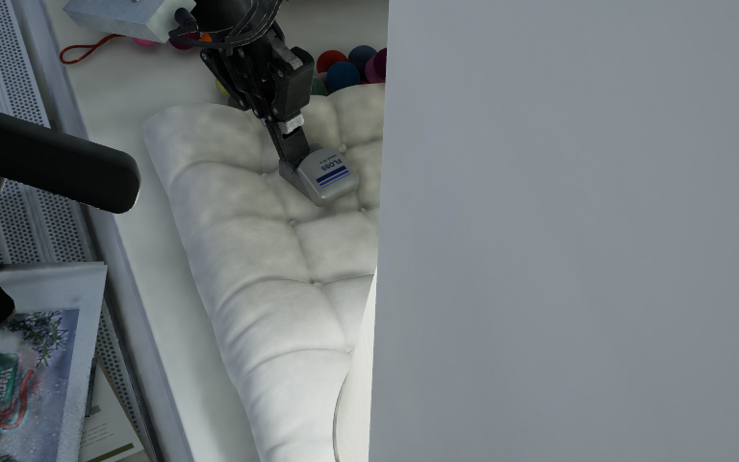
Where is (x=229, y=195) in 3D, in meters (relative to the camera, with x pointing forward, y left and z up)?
(1.656, 0.106, 0.027)

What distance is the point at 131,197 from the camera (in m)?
1.18

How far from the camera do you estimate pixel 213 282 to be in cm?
161.1

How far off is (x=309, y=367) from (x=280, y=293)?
7.7 cm

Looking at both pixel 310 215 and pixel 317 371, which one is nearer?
pixel 317 371

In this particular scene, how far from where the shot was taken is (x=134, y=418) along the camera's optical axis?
1.85 metres

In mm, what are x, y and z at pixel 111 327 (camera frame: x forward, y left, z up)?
(1926, 227, -85)

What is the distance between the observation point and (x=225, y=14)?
1.58 meters

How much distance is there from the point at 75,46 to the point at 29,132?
2.374 ft

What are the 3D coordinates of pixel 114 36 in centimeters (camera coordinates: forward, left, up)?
(188.5, 21.9, 16.8)

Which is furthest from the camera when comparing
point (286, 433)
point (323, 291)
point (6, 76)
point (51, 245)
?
point (6, 76)

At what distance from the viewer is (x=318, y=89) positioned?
5.882 ft

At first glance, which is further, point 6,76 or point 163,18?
point 6,76

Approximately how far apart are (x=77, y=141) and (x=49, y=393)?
67.4 cm

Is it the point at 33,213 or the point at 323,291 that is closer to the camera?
the point at 323,291

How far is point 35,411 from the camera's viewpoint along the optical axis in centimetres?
180.9

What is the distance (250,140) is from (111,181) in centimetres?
54.5

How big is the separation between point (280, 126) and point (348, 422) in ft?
1.32

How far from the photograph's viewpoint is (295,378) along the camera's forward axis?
1523 mm

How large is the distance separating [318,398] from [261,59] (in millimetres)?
264

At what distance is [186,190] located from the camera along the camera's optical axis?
168.1cm

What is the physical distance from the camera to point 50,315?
6.190ft

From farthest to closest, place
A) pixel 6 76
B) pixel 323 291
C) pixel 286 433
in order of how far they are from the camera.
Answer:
1. pixel 6 76
2. pixel 323 291
3. pixel 286 433
